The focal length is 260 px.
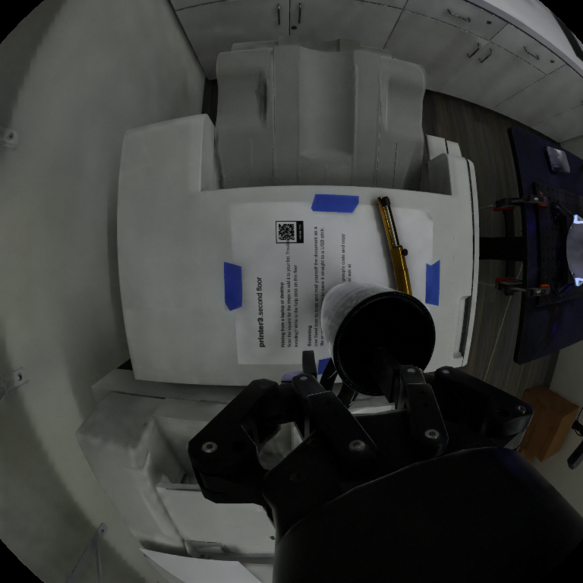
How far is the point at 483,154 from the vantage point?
48.56 inches

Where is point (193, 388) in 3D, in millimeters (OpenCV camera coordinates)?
(-156, 154, 381)

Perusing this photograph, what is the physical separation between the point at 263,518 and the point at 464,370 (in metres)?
1.70

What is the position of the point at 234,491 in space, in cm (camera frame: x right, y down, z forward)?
(-1.9, 6.7, 6.9)

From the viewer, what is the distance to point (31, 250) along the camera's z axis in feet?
0.95

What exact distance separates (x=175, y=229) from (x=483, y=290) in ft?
5.67

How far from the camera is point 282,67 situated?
297 mm

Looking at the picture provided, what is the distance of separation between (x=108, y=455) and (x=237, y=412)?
0.30 m

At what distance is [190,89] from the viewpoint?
0.92m

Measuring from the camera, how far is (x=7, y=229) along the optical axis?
23.2 centimetres

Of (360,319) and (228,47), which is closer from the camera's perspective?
(360,319)

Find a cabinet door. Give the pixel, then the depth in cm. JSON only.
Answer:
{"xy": [490, 80], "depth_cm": 81.8}

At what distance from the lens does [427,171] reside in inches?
15.10

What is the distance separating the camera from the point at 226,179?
1.300 feet

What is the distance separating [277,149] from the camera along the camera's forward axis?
372 mm

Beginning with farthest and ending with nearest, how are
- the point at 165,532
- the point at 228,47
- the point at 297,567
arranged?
1. the point at 228,47
2. the point at 165,532
3. the point at 297,567

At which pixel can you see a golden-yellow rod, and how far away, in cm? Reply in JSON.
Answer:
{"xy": [386, 209], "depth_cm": 31.7}

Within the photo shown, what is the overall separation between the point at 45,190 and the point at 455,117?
1982 mm

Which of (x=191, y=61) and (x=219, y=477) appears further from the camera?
(x=191, y=61)
